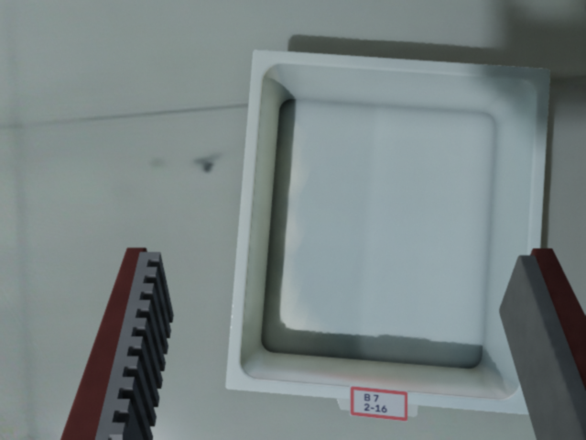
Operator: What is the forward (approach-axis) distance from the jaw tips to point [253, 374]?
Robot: 8.4 in
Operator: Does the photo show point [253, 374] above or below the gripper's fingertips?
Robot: below
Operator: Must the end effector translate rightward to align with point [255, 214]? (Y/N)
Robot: N
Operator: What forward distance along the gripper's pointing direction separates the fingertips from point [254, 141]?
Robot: 14.0 in
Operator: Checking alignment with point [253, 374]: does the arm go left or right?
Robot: left
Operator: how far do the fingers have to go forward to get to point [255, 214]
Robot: 12.6 in
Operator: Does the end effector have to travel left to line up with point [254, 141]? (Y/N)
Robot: Y
